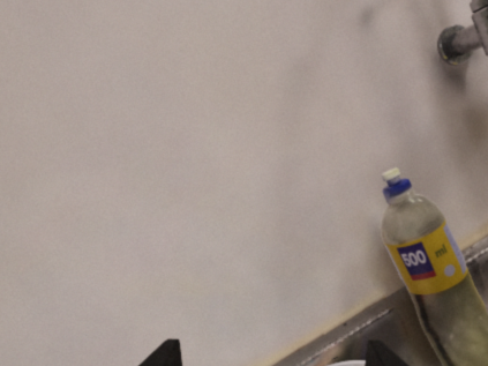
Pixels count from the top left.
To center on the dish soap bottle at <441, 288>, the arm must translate right.
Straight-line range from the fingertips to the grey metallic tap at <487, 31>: 40.0 cm.
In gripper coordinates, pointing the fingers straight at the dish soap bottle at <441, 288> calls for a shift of 14.6 cm to the right and 15.9 cm down.
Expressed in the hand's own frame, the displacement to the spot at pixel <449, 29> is 17.3 cm to the right, 3.5 cm up and 40.9 cm forward.
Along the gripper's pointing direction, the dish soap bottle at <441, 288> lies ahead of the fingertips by 25.2 cm.
